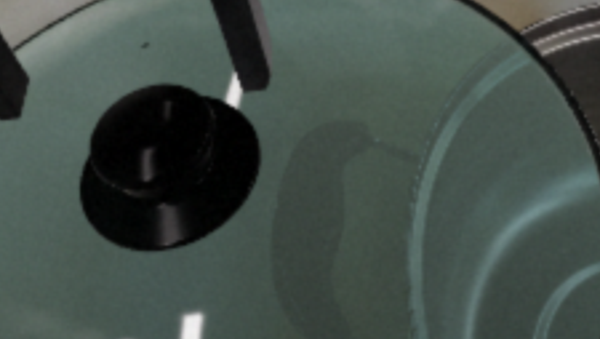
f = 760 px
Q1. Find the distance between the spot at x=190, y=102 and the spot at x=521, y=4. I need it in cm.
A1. 26.0cm.

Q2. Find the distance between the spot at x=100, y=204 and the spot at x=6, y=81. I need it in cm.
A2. 4.9cm.

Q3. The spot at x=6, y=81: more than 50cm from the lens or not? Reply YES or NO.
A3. NO.

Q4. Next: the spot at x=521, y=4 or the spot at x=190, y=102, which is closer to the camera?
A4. The spot at x=190, y=102.

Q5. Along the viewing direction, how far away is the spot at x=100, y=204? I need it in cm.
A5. 23.5cm.

